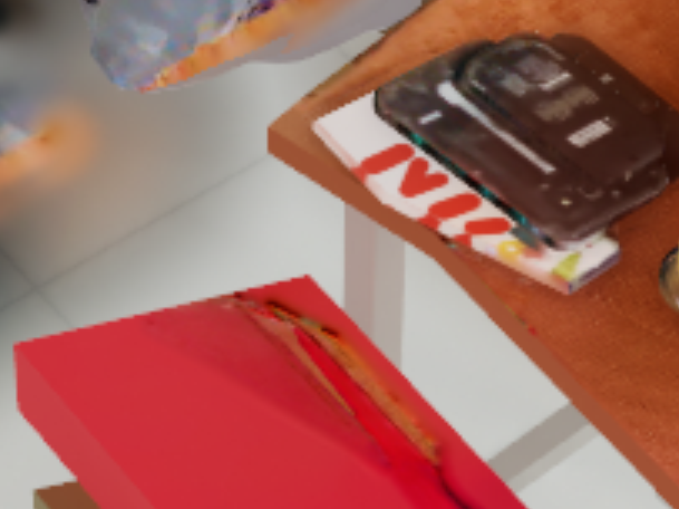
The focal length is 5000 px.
measured depth of the spot at (550, 282) (meters): 2.63
the dark brown rounded slab @ (576, 115) camera depth (meters): 2.67
the large dark brown phone @ (463, 118) observed depth (meters): 2.68
the large dark brown phone @ (463, 118)–the spot at (657, 182) distance (meters): 0.11
depth to the spot at (419, 132) (meters): 2.67
